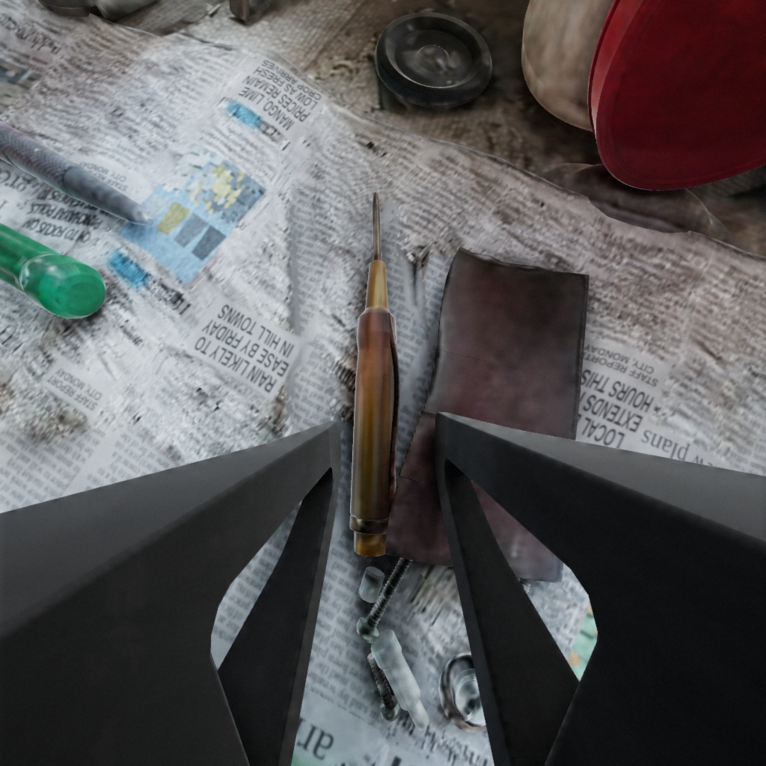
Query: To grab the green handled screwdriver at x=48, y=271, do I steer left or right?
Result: left
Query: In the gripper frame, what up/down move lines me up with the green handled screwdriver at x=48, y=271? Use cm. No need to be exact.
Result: 5 centimetres up
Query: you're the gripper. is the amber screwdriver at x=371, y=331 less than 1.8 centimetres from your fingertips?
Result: no
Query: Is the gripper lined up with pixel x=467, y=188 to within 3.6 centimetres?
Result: no
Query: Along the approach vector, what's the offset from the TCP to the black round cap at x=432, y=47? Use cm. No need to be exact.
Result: approx. 10 centimetres
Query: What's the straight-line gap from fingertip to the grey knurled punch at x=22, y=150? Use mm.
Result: approx. 172 millimetres
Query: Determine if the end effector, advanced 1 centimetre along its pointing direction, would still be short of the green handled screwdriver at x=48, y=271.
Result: yes
